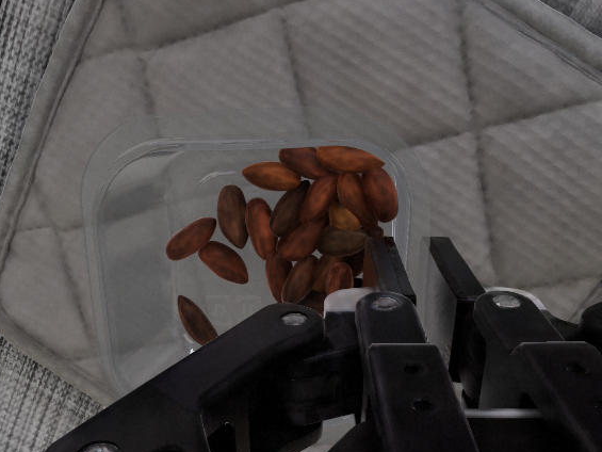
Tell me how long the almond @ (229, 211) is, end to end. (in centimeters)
2
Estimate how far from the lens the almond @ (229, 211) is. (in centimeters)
18
